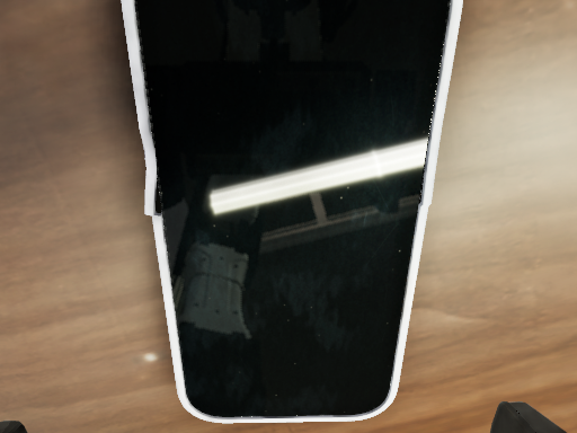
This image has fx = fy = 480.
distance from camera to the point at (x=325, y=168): 4.9 inches
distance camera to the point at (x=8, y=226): 5.7 inches
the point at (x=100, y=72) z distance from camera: 4.9 inches
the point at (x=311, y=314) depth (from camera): 5.8 inches
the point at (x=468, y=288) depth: 6.3 inches
